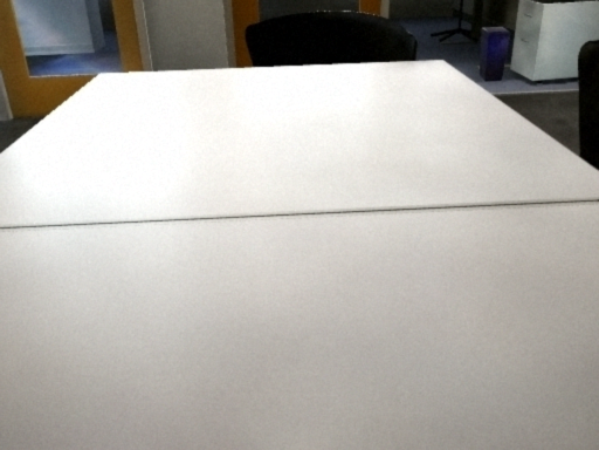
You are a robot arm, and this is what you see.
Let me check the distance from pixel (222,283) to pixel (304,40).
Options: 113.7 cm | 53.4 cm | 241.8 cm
113.7 cm
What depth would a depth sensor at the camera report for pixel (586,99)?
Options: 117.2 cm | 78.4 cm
117.2 cm
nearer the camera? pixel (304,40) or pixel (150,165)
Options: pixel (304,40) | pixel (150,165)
pixel (150,165)
